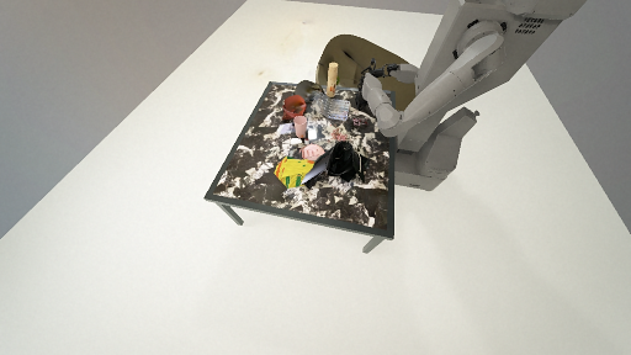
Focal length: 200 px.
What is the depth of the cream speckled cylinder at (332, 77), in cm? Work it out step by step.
Actual size ~ 23.7 cm
Edge pixels: (331, 97), (333, 63)
Apparent size = sqrt((333 - 331)**2 + (97 - 63)**2) = 34 px
Depth = focal length * actual size / apparent size = 200 * 23.7 / 34 = 139.4 cm
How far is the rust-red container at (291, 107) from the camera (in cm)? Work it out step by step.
Actual size ~ 17.7 cm
Edge pixels: (282, 107), (306, 107)
Apparent size = 306 - 282 = 24 px
Depth = focal length * actual size / apparent size = 200 * 17.7 / 24 = 147.5 cm
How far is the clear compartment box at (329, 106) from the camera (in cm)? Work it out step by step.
Actual size ~ 25.5 cm
Edge pixels: (313, 100), (346, 112)
Apparent size = sqrt((346 - 313)**2 + (112 - 100)**2) = 35 px
Depth = focal length * actual size / apparent size = 200 * 25.5 / 35 = 145.7 cm
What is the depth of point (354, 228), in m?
1.005
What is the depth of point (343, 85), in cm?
229.7
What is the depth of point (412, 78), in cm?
133.8
